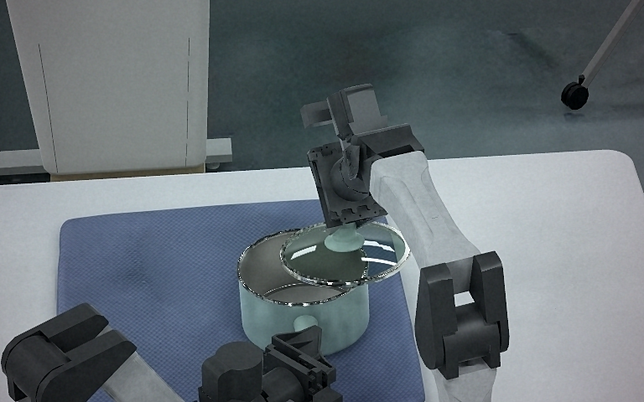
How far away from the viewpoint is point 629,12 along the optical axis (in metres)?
4.87

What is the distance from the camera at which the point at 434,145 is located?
486.6 centimetres

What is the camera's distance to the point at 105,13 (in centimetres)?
423.2

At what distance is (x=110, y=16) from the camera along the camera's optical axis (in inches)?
166.76

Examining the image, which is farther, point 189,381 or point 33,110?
point 33,110

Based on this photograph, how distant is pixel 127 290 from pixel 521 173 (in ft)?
2.02

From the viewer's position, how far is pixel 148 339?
306.4cm

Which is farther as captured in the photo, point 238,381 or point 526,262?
point 526,262

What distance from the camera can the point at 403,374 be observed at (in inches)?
117.71

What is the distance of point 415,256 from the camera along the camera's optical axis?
2678 millimetres

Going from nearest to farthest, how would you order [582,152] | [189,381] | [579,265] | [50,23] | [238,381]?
[238,381] < [189,381] < [579,265] < [582,152] < [50,23]

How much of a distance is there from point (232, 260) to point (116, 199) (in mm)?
249

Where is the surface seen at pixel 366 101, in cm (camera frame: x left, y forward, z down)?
(-5.2, 281.8, -11.8)

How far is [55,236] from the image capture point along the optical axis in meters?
3.29

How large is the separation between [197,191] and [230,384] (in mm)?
657

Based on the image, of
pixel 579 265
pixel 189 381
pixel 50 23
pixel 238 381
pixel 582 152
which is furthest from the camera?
pixel 50 23

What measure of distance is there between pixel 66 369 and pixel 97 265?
25.55 inches

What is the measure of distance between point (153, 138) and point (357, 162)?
5.470 feet

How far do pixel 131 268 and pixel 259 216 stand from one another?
0.21 m

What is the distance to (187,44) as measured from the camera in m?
4.28

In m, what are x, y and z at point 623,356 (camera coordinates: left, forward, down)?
(-0.387, 3.036, 0.200)

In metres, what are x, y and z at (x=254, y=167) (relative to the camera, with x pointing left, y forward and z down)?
(0.137, 4.813, -0.069)

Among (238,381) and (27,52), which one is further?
(27,52)
